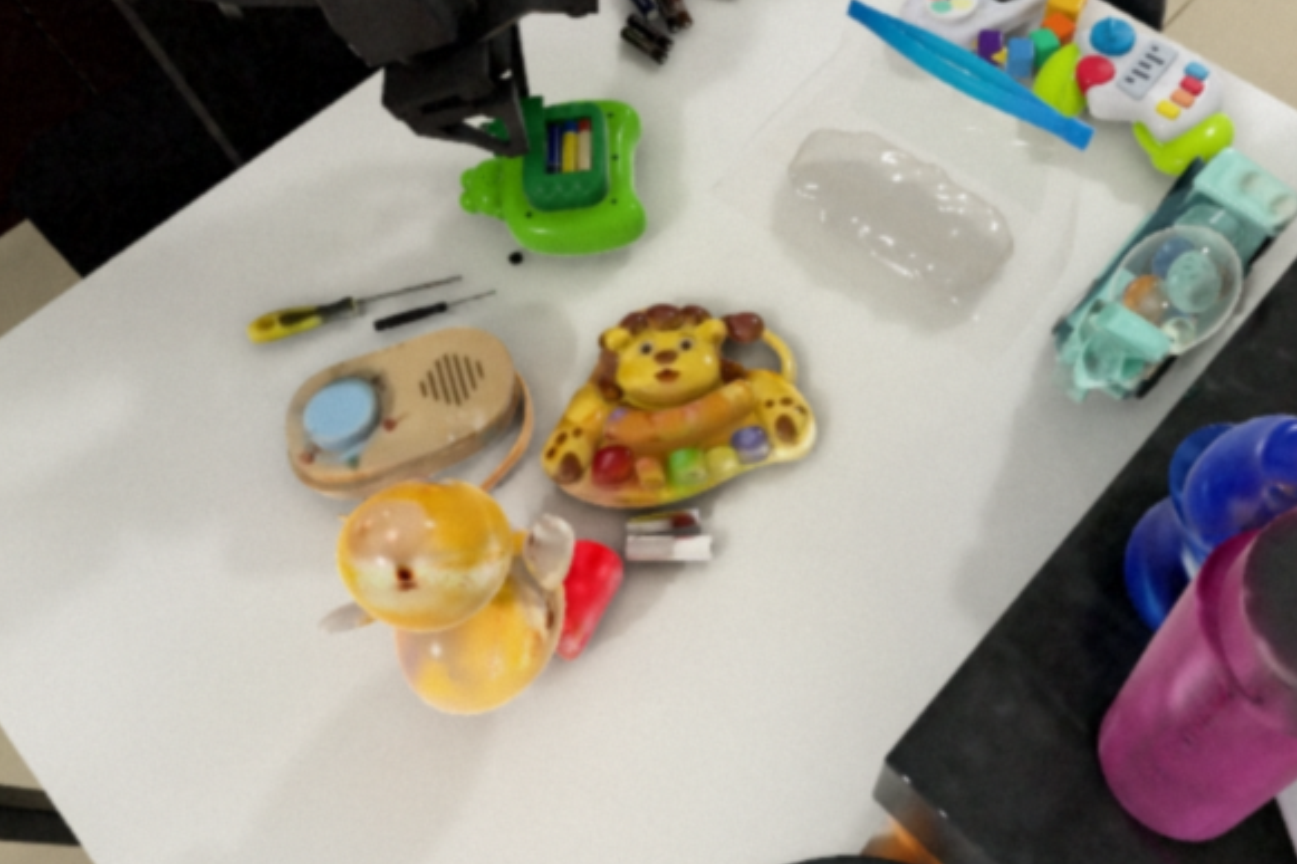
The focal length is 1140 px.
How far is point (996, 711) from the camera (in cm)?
54.3
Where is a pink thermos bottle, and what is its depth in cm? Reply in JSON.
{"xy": [1157, 755], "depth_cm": 44.9}
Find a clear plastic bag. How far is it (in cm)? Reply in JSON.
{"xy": [987, 159], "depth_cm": 75.8}
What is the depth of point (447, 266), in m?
0.78
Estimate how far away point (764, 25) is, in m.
0.89
